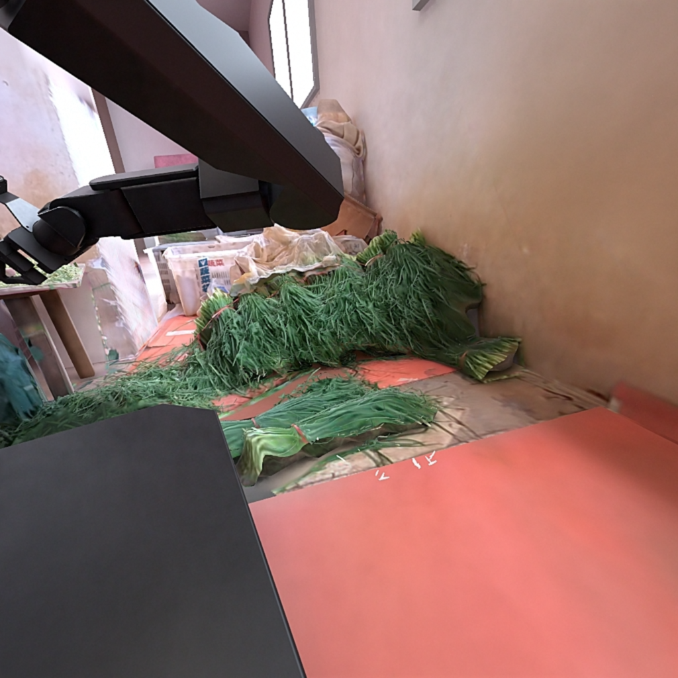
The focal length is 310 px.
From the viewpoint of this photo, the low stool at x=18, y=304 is 780 mm away.
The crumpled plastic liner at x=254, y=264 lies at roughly 1235 mm from the camera.
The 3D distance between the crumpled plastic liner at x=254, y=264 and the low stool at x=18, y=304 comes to 685 mm.
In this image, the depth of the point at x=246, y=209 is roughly 406 mm.
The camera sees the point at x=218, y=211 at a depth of 405 mm.
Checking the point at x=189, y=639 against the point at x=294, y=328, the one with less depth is the point at x=189, y=639.
